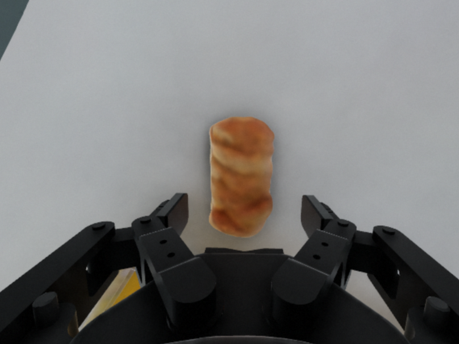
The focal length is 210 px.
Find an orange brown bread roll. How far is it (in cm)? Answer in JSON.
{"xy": [250, 137], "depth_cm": 17.3}
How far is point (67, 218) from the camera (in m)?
0.222
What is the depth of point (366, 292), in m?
0.242
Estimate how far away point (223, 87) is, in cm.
19.9
